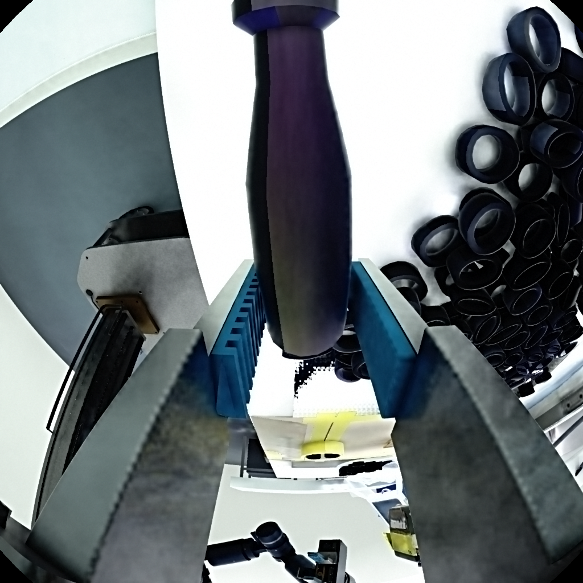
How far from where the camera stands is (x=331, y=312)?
0.068 meters

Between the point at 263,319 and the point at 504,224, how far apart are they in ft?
0.450

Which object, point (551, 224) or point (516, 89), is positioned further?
point (551, 224)

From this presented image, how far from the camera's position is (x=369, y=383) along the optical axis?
27.4 cm

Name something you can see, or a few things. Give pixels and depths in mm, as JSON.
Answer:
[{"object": "black screwdriver", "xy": [303, 143], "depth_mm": 40}, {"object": "black ring", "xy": [528, 301], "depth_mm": 153}]

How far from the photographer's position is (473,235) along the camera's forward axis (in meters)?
0.113

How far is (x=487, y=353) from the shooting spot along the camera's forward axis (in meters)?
0.195

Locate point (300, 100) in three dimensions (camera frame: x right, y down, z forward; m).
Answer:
(0.002, -0.031, 0.036)

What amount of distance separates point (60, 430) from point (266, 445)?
1.752 feet

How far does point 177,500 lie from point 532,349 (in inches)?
12.93

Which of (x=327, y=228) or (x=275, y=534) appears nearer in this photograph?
(x=327, y=228)

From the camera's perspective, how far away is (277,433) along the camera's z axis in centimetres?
41.8

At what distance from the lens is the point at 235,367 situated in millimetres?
42

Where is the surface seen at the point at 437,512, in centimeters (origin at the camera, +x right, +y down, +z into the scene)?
(2.0, 3.0, 2.3)

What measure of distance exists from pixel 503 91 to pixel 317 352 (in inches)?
5.52

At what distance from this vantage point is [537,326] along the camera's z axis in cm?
17.3

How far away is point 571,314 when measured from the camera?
16.4cm

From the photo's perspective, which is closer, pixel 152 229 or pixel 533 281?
pixel 533 281
